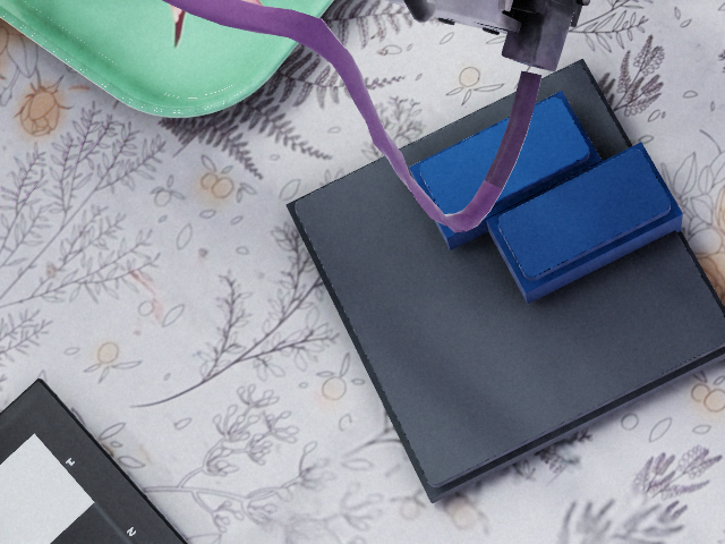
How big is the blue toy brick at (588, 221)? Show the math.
Actual size ≈ 6.5 cm
Edges: (505, 264), (665, 183)
Size in pixels = √((665 - 505)² + (264 - 183)²) = 179 px
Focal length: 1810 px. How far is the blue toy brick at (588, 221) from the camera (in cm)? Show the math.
Depth = focal length × actual size / size in pixels = 1810 × 6.5 / 179 = 65.7 cm
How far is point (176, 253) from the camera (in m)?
0.708
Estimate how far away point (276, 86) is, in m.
0.723
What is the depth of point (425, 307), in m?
0.673
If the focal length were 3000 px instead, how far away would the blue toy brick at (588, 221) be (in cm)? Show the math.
Depth = focal length × actual size / size in pixels = 3000 × 6.5 / 179 = 108.9 cm
